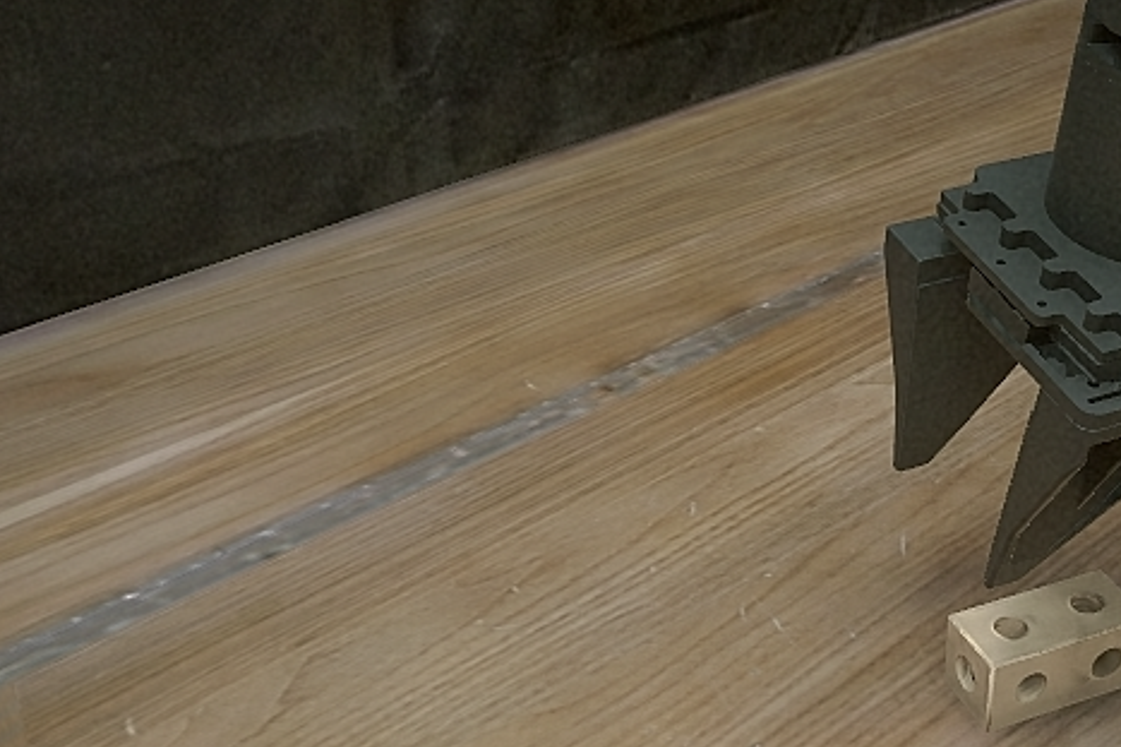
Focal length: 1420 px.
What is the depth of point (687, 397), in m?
0.660
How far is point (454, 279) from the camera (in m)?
0.770
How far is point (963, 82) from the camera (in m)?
1.004
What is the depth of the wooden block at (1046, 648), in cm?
47.3
